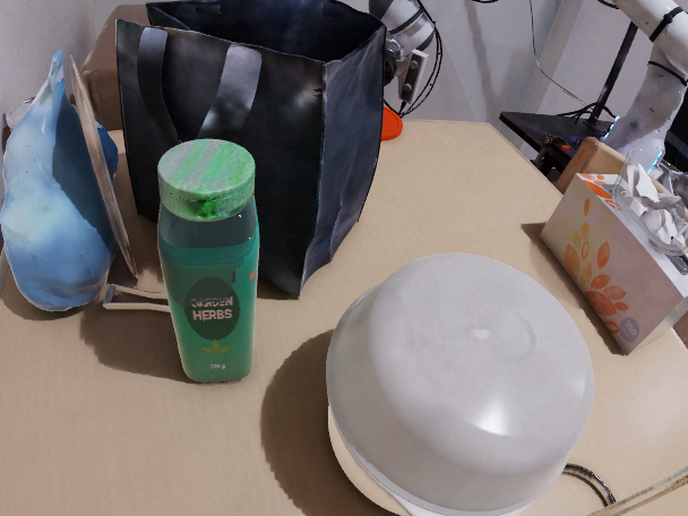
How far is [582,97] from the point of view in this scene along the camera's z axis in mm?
1933

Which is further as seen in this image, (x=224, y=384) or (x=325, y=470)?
(x=224, y=384)

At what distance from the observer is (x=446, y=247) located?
20.81 inches

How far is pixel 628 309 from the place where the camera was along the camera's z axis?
17.59 inches

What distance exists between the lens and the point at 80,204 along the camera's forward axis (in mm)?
315

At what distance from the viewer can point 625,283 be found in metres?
0.450

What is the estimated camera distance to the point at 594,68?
179.7 cm

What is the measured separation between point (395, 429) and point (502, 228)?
0.440 metres

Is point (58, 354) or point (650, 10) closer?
point (58, 354)

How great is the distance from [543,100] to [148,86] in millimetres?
2037

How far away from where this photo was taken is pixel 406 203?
1.898 ft

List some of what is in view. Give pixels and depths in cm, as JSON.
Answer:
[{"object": "green bottle", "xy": [221, 350], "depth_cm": 30.5}, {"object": "white domed lid", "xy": [487, 435], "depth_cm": 20.4}, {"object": "tissue box", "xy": [622, 287], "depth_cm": 45.4}, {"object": "blue bag", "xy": [71, 244], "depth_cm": 30.1}]

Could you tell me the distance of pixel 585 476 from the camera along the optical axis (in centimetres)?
32.5

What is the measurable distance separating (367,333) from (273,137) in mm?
160

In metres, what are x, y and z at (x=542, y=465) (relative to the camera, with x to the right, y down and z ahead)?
(0.116, 0.121, 0.205)

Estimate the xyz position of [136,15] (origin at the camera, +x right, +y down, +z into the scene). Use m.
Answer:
(-0.526, -0.619, 0.852)

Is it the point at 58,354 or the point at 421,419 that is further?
the point at 58,354

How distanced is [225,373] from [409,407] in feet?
0.582
